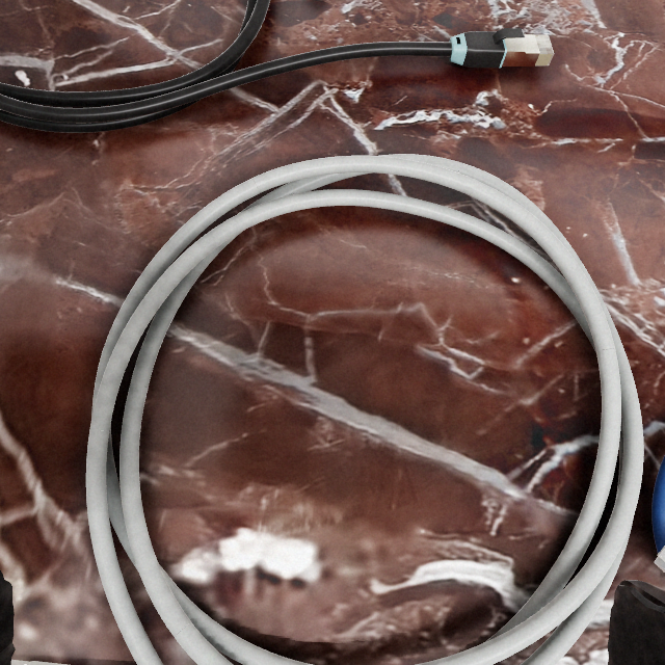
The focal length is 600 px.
> Are the camera and the grey ethernet cable at (550, 603) separated by more than 33 centimeters?
no
> Please report how much more distance separates the camera from the black ethernet cable at (467, 50) than from the point at (602, 645). Answer in a sentence.
Compared with the point at (602, 645), the black ethernet cable at (467, 50) is farther from the lens by 6.1 centimeters.
> How much farther from the camera is the point at (371, 1) than the point at (42, 495)? Answer in a sentence.
The range offset of the point at (371, 1) beyond the point at (42, 495) is 8.0 centimeters.
> How far does the point at (260, 98) lie from the point of view of this shot? Answer in a sentence.
From the viewpoint of this photo, the point at (260, 98) is 25.5 centimeters away.
> depth of the point at (452, 555)
Answer in a sentence.
From the lens, the point at (452, 555) is about 20.0 centimeters away.
> Compute the depth of the point at (499, 482) in camera coordinates. Answer in a sentence.
The point at (499, 482) sits 20.8 centimeters from the camera.
> is the camera less than 50 centimeters away from the point at (68, 403)
yes
